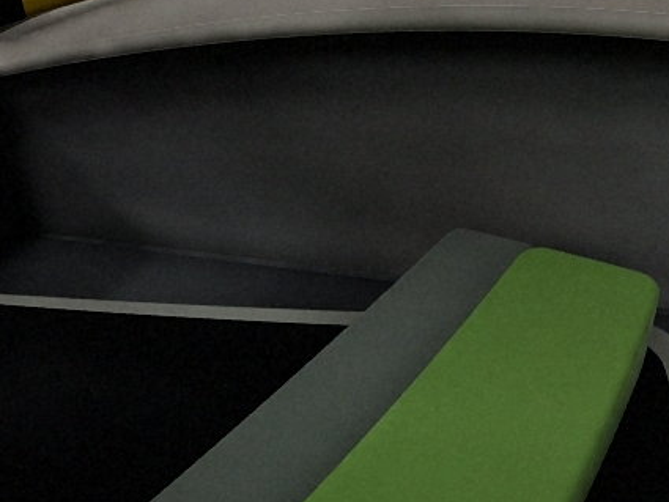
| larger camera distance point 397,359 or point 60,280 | Point 60,280 |
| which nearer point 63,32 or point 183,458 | Point 183,458 |
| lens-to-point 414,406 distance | 6.1 cm |
